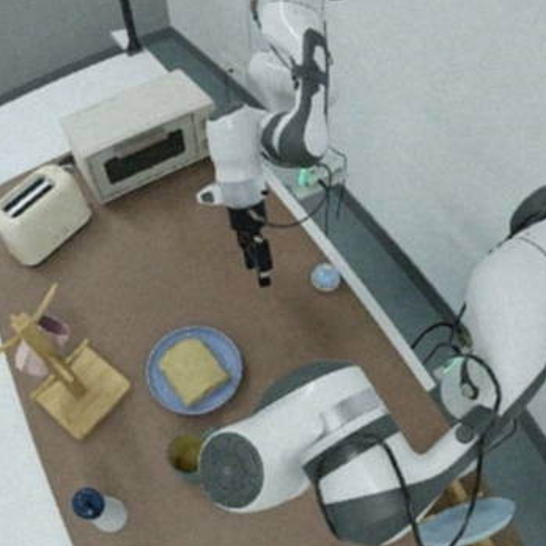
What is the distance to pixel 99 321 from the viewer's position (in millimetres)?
1124

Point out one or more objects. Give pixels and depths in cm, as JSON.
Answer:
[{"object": "bread", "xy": [199, 361], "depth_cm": 104.7}, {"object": "wooden mug rack", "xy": [96, 394], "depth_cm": 100.9}, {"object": "white toaster oven", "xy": [154, 147], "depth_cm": 126.8}, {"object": "cream toaster", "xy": [22, 219], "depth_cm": 109.9}, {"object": "blue plate", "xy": [166, 395], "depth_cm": 101.9}]

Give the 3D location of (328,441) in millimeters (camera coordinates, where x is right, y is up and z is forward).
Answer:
(50, -143, 423)

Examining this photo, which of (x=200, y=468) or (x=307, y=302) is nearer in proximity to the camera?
(x=200, y=468)

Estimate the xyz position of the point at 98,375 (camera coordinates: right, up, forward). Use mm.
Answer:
(-371, -216, 1033)

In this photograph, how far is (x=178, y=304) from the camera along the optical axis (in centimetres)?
115.4

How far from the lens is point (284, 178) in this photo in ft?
4.92

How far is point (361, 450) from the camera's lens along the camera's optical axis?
0.41 m

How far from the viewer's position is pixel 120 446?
37.89 inches

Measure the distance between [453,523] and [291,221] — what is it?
2.627 ft

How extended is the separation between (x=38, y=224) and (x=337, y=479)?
996 mm

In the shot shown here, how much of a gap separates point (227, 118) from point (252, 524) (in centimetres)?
73.9

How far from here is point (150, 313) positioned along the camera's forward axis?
1.14 metres

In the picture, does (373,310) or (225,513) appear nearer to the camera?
(225,513)

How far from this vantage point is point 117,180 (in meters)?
1.27

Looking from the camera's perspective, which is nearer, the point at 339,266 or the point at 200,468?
the point at 200,468

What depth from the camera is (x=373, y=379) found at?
106.2 centimetres

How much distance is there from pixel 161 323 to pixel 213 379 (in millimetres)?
195
